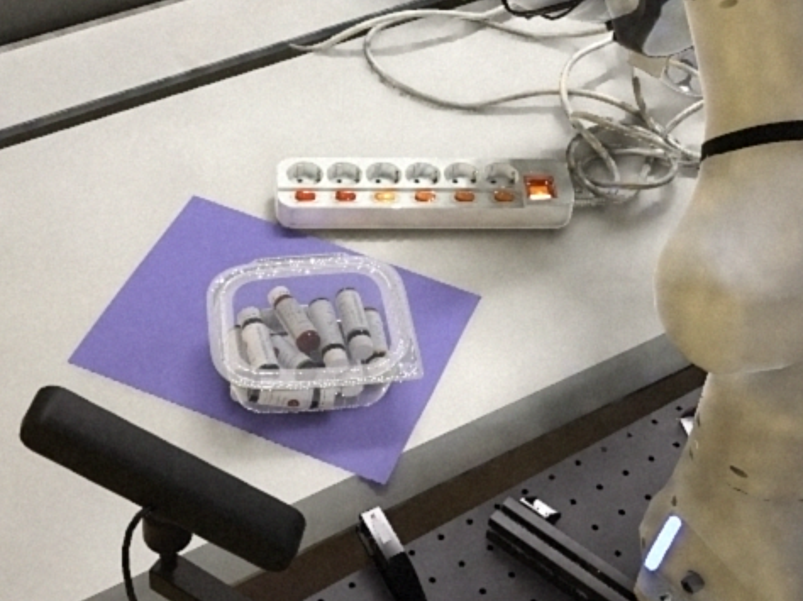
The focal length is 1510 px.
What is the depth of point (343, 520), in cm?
132.9
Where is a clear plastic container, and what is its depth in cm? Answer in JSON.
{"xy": [331, 334], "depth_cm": 138.9}
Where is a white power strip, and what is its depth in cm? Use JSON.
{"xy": [444, 207], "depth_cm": 157.6}
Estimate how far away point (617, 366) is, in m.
1.474
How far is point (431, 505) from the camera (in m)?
2.201
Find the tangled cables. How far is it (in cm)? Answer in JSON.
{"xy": [659, 153], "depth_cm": 167.9}
